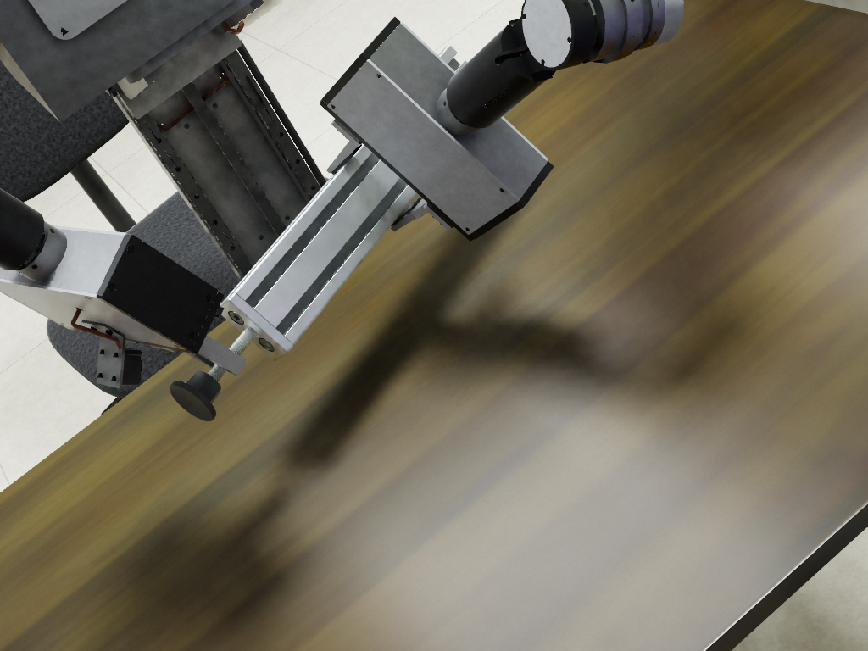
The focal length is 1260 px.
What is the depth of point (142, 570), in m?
1.00
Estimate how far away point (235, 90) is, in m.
1.44
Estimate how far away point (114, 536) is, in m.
1.05
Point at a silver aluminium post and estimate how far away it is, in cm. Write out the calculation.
Pixel: (293, 301)
Opposite edges: (288, 226), (348, 278)
Span in the image = √((348 − 288)² + (278 − 226)²) = 79 px
True span ≈ 6.1 cm
Distance from the camera = focal length × true span ÷ span in the image = 1260 × 6.1 ÷ 79 = 97.3 cm
